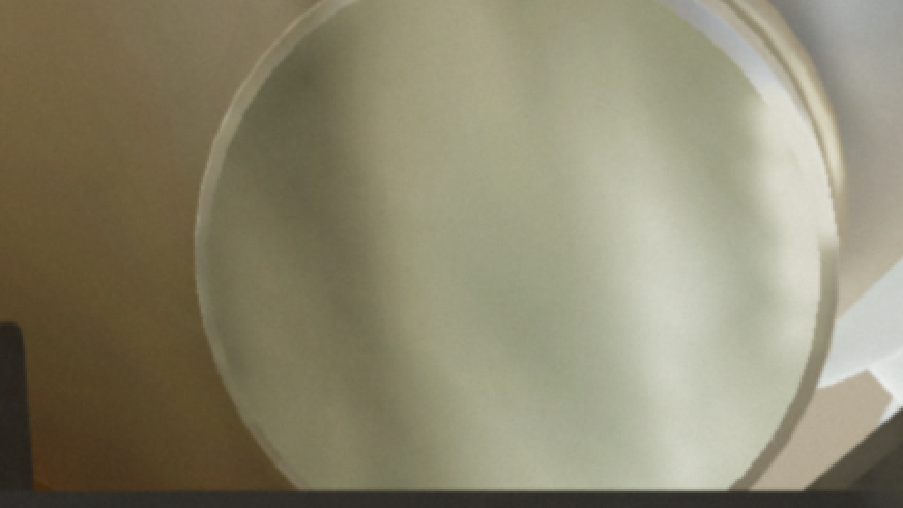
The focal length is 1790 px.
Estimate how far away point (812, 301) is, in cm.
13.1
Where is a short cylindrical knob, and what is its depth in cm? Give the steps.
Position in the image: (663, 185)
Edge pixels: (198, 199), (847, 199)
Size in pixels = 847 - 198 = 649 px
Actual size ~ 4.9 cm
Distance = focal length * actual size / size in pixels = 1790 * 4.9 / 649 = 13.5 cm
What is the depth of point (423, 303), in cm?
13.6
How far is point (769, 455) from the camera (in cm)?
13.3
